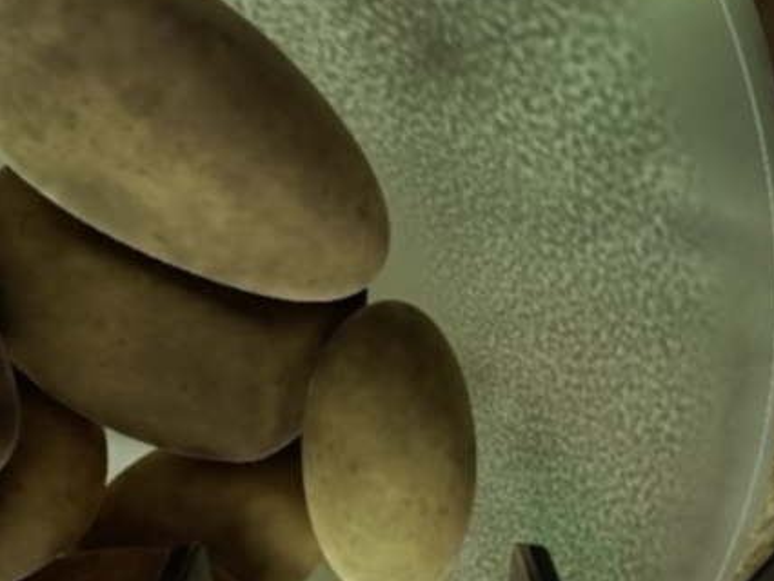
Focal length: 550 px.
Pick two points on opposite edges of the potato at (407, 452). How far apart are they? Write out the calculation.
Actual size ~ 4.3 cm
Endpoints: (302, 452), (476, 452)
Size in pixels = 476 - 302 = 174 px
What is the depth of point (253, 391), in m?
0.13
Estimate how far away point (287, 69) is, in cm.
9.6
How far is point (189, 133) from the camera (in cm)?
8.6
